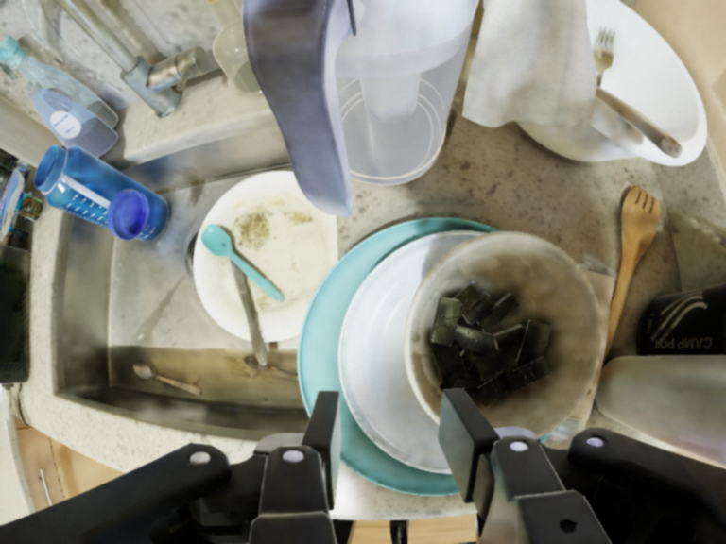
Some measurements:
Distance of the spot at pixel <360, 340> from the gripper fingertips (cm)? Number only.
17.5
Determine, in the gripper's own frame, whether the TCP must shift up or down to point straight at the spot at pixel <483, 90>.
up
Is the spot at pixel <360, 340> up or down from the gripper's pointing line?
down
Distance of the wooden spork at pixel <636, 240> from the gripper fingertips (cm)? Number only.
36.7
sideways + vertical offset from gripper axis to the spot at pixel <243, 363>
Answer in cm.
left by 20.0; down by 10.5
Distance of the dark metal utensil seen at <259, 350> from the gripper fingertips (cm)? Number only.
37.5
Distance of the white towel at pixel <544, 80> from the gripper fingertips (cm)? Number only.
20.9
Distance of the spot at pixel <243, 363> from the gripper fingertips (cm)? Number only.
42.8
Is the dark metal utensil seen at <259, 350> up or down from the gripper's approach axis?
down
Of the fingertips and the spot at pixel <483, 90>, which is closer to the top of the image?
the spot at pixel <483, 90>
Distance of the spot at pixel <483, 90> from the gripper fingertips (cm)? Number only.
18.7
